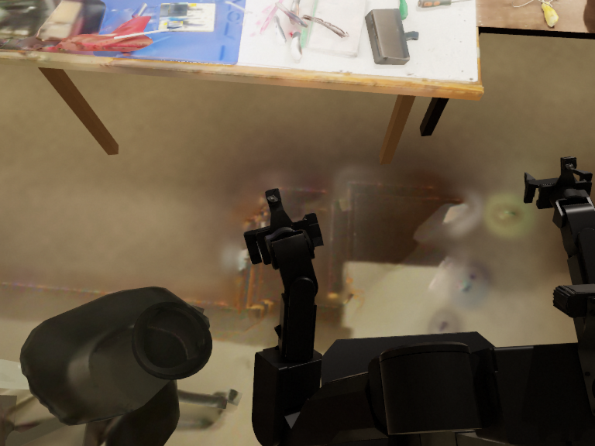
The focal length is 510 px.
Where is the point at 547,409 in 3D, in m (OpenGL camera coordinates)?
(0.298, -0.222, -0.605)

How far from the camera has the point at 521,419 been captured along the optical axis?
60.2 centimetres

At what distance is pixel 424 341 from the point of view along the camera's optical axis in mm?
1733

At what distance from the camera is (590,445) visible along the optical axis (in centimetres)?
69.8

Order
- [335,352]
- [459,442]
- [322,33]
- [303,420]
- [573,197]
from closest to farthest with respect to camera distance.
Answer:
[303,420], [459,442], [573,197], [322,33], [335,352]

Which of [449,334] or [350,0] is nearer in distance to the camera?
[350,0]

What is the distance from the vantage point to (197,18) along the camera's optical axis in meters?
1.44

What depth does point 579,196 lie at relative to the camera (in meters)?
1.12

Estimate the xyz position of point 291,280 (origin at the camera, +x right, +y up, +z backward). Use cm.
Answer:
(-1.0, -9.9, -87.0)

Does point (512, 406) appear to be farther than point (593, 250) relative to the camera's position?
No

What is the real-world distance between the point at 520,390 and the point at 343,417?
259mm

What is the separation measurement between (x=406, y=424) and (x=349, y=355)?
1.12m

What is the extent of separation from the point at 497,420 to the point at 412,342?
1.13 meters

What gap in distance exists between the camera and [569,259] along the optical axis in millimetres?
1103

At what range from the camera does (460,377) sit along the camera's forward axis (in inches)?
24.68

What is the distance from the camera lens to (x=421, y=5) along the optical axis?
4.696ft

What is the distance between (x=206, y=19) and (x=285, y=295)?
0.90m
